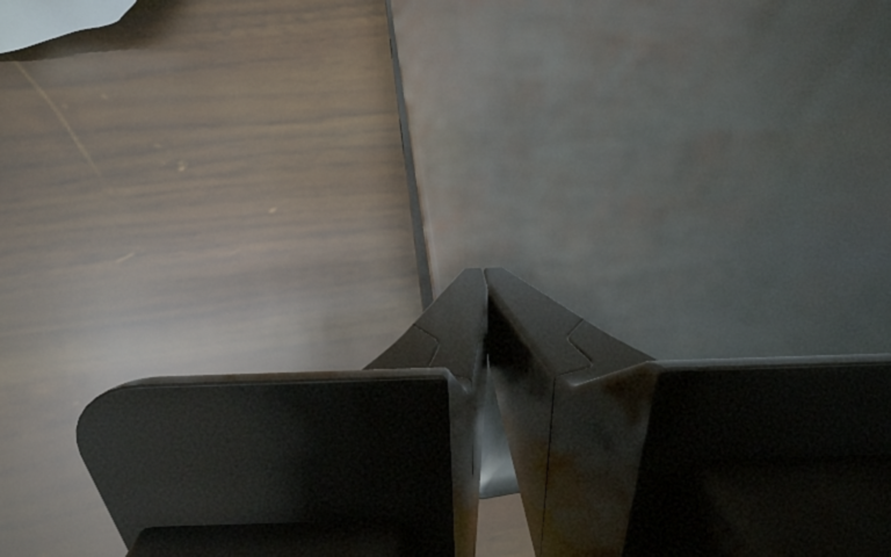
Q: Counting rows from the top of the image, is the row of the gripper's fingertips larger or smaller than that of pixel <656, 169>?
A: Larger.
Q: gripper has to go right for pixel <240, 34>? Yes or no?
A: No.
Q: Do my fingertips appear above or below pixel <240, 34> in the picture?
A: Below.
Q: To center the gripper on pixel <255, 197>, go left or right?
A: Left.
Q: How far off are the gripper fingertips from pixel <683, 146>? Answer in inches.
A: 3.1 inches.
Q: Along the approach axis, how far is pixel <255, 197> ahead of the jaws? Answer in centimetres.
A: 7.3 centimetres.
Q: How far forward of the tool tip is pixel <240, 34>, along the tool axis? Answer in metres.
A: 0.100 metres.
